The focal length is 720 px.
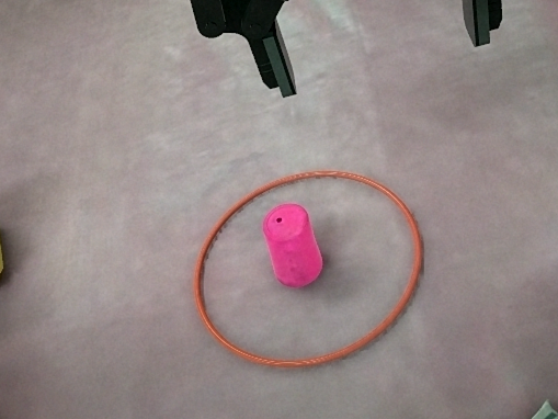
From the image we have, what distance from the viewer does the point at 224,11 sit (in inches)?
12.19

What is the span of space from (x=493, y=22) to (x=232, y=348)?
0.228 metres

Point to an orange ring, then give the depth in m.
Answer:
(377, 332), 0.404 m

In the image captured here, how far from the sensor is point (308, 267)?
43.1 centimetres

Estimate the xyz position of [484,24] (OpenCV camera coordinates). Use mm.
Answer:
(92, -83, 321)

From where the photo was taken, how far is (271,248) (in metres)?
0.422

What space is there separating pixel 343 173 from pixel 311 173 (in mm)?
22

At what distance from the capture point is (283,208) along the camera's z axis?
1.396 feet

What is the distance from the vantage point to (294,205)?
1.391ft

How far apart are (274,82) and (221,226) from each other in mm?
167

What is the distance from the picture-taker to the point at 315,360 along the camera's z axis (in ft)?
1.322

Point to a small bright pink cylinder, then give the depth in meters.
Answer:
[282, 231], 0.415 meters

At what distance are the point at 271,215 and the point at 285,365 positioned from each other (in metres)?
0.086

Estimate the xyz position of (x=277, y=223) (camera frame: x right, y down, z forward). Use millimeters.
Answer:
(-1, 8, 420)

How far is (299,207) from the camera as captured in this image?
0.422 m

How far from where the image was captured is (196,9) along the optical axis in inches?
11.89
